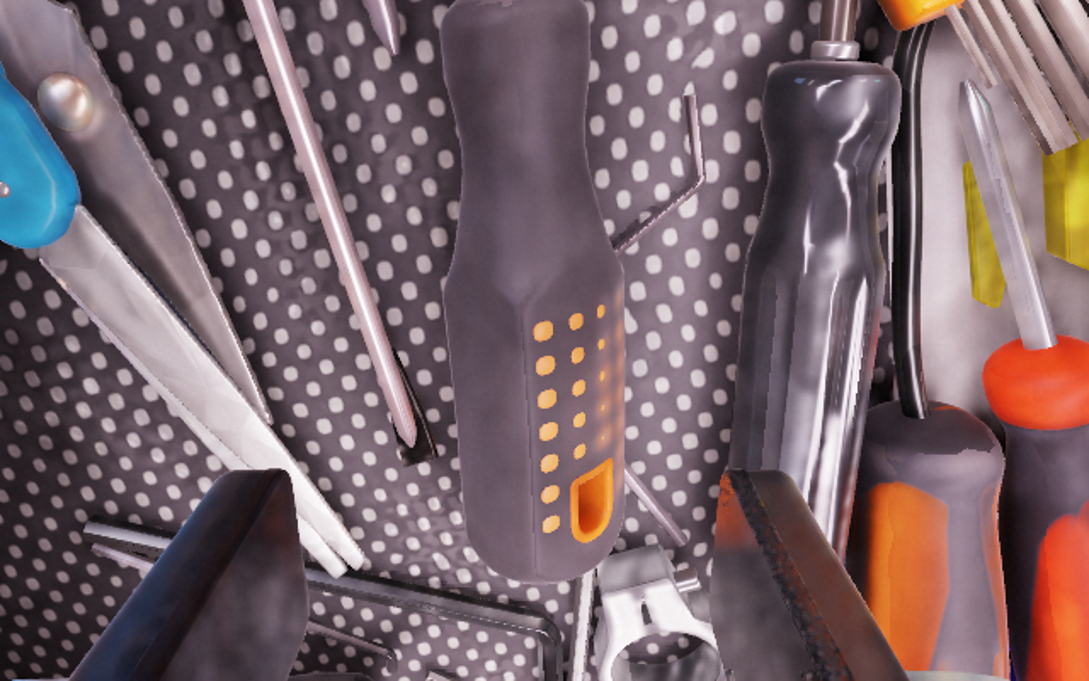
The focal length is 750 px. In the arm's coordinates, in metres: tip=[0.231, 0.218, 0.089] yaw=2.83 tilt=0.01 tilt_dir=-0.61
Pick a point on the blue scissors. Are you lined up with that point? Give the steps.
Blue scissors: at (189, 385)
Spot straight below the gripper: (520, 386)
Gap right in the image ≈ -0.062 m
Gap up in the image ≈ -0.009 m
Image right, in the arm's axes = (cos(yaw), sin(yaw)) = (cos(2.83), sin(2.83)) = (-0.952, 0.307)
Image up, in the arm's axes = (-sin(yaw), cos(yaw)) = (-0.307, -0.952)
Move = gap right · image right + gap up · image up = -0.062 · (-0.952, 0.307) + (-0.009) · (-0.307, -0.952) = (0.062, -0.010) m
New position = tip + move = (0.231, 0.218) + (0.062, -0.010) = (0.293, 0.208) m
Distance to move = √(0.062² + (-0.010)²) = 0.063 m
Lined up (within 0.02 m)? 0.063 ≥ 0.02, so no
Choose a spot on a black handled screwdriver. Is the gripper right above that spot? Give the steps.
Black handled screwdriver: at (819, 377)
Spot straight below the gripper: (520, 386)
Gap right in the image ≈ 0.050 m
Gap up in the image ≈ -0.001 m
Image right, in the arm's axes = (cos(yaw), sin(yaw)) = (cos(2.83), sin(2.83)) = (-0.952, 0.307)
Image up, in the arm's axes = (-sin(yaw), cos(yaw)) = (-0.307, -0.952)
Move = gap right · image right + gap up · image up = 0.050 · (-0.952, 0.307) + (-0.001) · (-0.307, -0.952) = (-0.047, 0.016) m
New position = tip + move = (0.231, 0.218) + (-0.047, 0.016) = (0.184, 0.234) m
Distance to move = √((-0.047)² + 0.016²) = 0.050 m
Lined up (within 0.02 m)? 0.050 ≥ 0.02, so no
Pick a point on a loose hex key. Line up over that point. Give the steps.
Loose hex key: at (700, 174)
Spot straight below the gripper: (520, 386)
Gap right in the image ≈ 0.032 m
Gap up in the image ≈ 0.029 m
Image right, in the arm's axes = (cos(yaw), sin(yaw)) = (cos(2.83), sin(2.83)) = (-0.952, 0.307)
Image up, in the arm's axes = (-sin(yaw), cos(yaw)) = (-0.307, -0.952)
Move = gap right · image right + gap up · image up = 0.032 · (-0.952, 0.307) + 0.029 · (-0.307, -0.952) = (-0.039, -0.018) m
New position = tip + move = (0.231, 0.218) + (-0.039, -0.018) = (0.192, 0.200) m
Distance to move = √((-0.039)² + (-0.018)²) = 0.043 m
Lined up before the move (within 0.02 m)? 0.043 ≥ 0.02, so no
